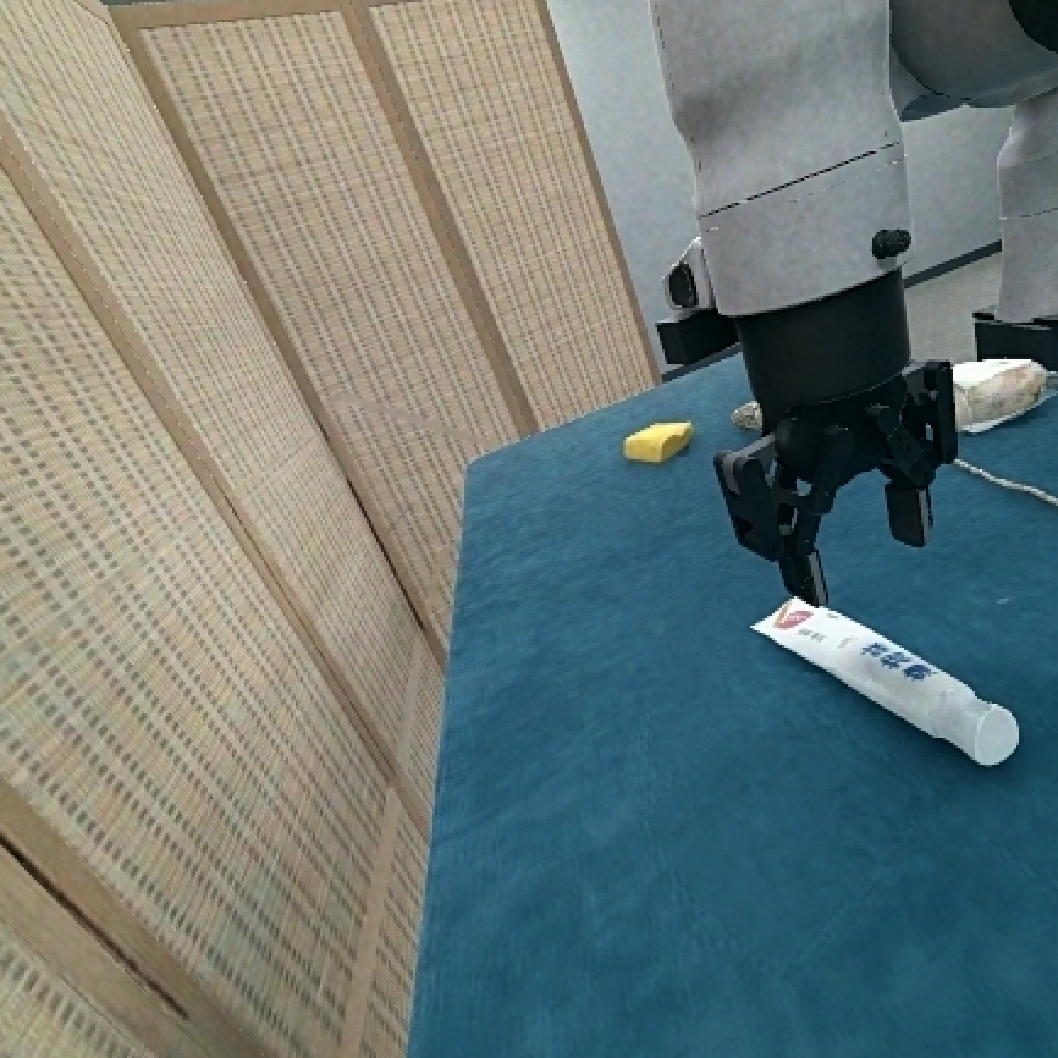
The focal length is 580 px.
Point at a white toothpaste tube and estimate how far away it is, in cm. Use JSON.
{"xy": [858, 668], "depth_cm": 36.1}
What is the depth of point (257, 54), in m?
1.138
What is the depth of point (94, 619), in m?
0.534
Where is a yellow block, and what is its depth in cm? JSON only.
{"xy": [648, 438], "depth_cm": 87.1}
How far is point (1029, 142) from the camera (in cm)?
75.1
